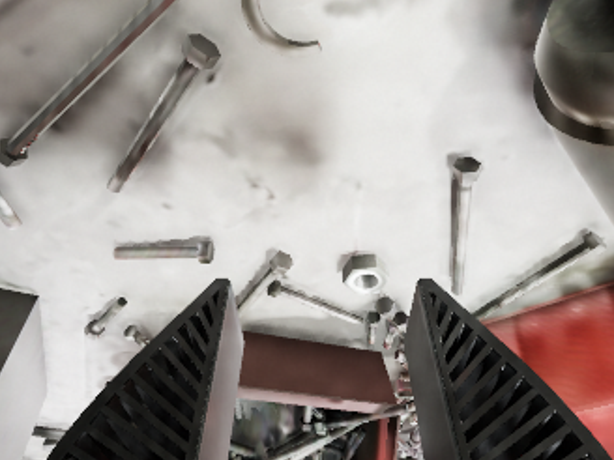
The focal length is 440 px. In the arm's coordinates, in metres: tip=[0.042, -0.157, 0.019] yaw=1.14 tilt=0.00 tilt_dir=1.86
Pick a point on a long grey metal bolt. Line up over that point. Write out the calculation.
Long grey metal bolt: pixel (62, 98)
Spot straight below the gripper: (320, 183)
Offset right in the picture: about -0.070 m
Offset up in the picture: about 0.034 m
Picture right, in the arm's axes = (cos(yaw), sin(yaw)) = (cos(1.14), sin(1.14)) = (0.418, 0.909)
Picture up, in the arm's axes = (-sin(yaw), cos(yaw)) = (-0.909, 0.418)
Move = offset right * picture right + offset up * picture up = -0.070 * (0.418, 0.909) + 0.034 * (-0.909, 0.418) = (-0.060, -0.049) m
New position = tip + move = (0.042, -0.157) + (-0.060, -0.049) = (-0.018, -0.206) m
Distance to move = sqrt((-0.060)^2 + (-0.049)^2) = 0.077 m
Lined up before moving (within 0.02 m)? 0.077 >= 0.02, so no
